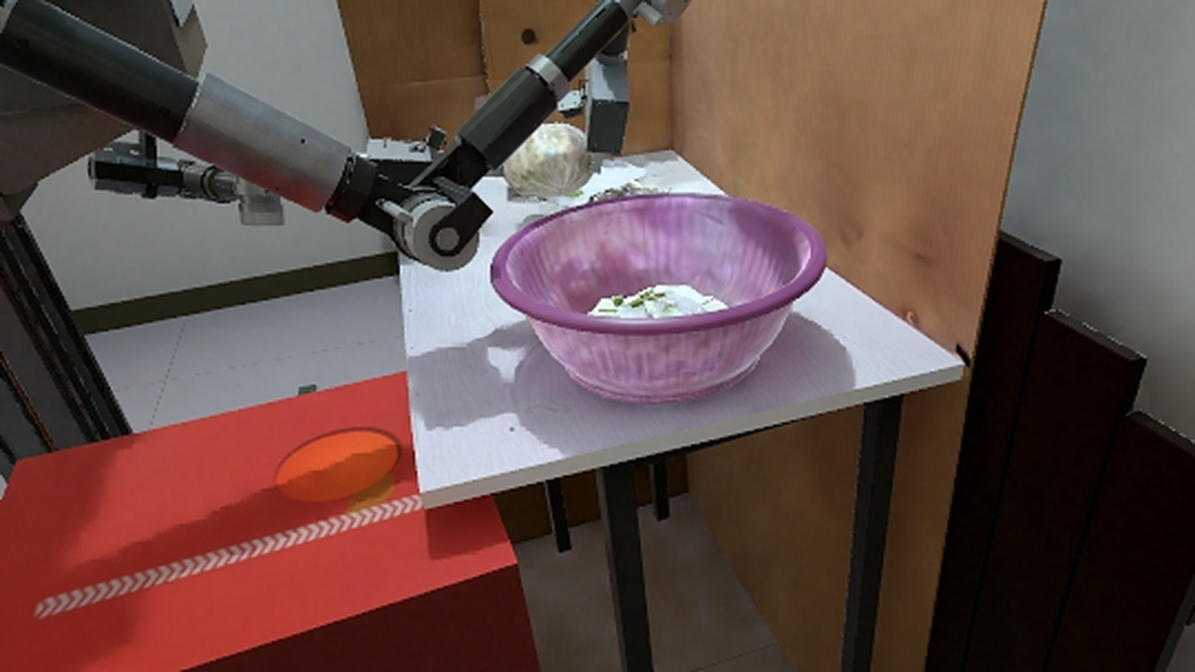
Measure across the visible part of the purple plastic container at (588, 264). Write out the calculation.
Actual span ≈ 26.0 cm
Edges: (499, 298), (799, 298)
Apparent span = 799 - 499 = 300 px
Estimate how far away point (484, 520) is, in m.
0.732
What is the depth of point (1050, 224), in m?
0.862
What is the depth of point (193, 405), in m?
2.354
